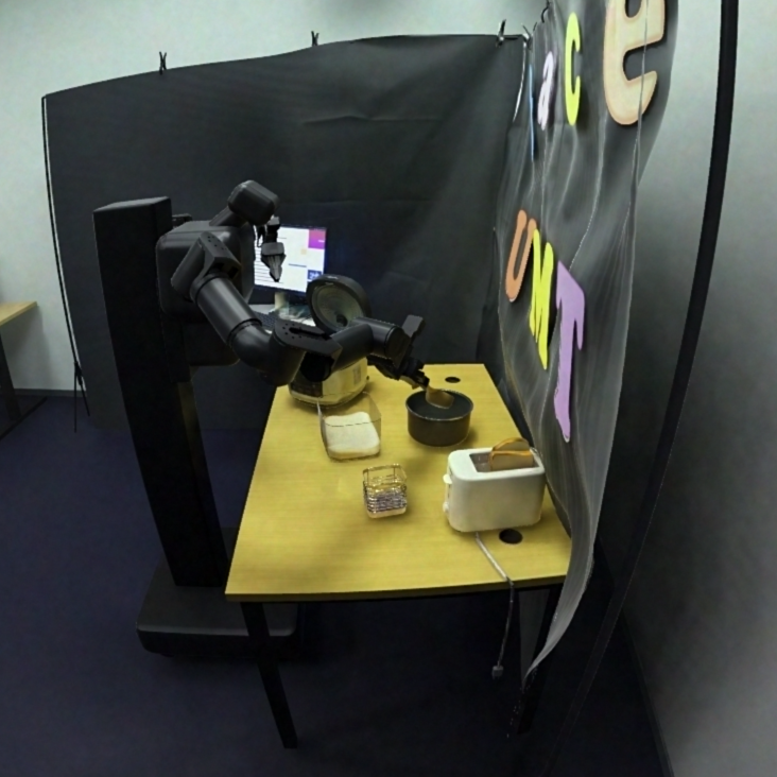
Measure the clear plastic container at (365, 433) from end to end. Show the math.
True span ≈ 17.9 cm
Edges: (320, 428), (380, 422)
Apparent span = √((380 − 320)² + (428 − 422)²) = 60 px
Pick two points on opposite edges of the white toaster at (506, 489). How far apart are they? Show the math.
True span ≈ 23.2 cm
Edges: (445, 491), (544, 488)
Apparent span = √((544 − 445)² + (491 − 488)²) = 99 px
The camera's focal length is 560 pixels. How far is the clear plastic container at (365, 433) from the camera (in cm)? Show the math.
Depth = focal length × true span ÷ apparent span = 560 × 17.9 ÷ 60 = 167.1 cm
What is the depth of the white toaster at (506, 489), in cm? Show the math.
Depth = focal length × true span ÷ apparent span = 560 × 23.2 ÷ 99 = 131.2 cm
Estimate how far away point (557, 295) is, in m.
1.005
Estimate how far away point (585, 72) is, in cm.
87.5
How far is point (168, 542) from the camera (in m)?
1.662
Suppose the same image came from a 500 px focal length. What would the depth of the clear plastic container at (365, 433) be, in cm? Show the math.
Depth = focal length × true span ÷ apparent span = 500 × 17.9 ÷ 60 = 149.2 cm
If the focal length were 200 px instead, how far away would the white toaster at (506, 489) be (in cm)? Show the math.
Depth = focal length × true span ÷ apparent span = 200 × 23.2 ÷ 99 = 46.9 cm
